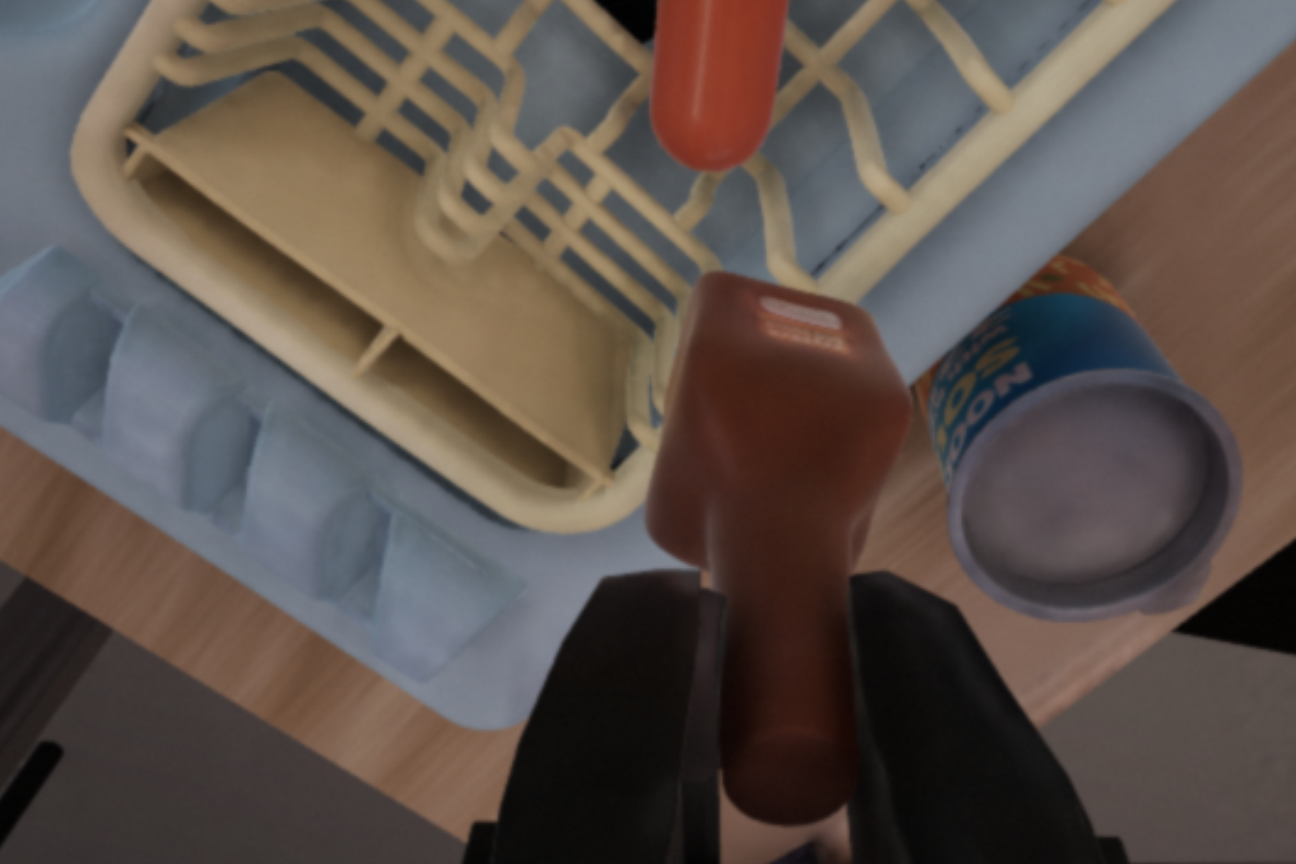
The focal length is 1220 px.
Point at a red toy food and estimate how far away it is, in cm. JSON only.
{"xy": [699, 84], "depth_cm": 24.5}
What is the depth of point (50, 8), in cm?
23.7
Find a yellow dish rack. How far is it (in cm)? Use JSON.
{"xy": [508, 433], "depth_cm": 27.6}
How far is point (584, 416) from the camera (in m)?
0.267
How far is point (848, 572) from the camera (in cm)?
15.2
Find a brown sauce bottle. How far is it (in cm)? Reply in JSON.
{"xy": [779, 496], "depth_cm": 15.7}
